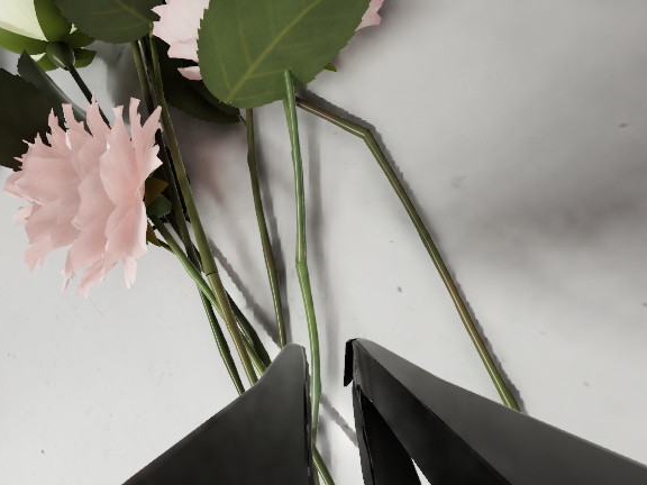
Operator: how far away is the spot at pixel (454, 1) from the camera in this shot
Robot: 12 centimeters
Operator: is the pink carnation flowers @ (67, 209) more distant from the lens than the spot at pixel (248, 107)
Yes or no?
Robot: no
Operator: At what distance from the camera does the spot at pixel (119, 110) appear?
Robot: 11 centimeters
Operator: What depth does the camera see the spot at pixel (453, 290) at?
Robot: 12 centimeters
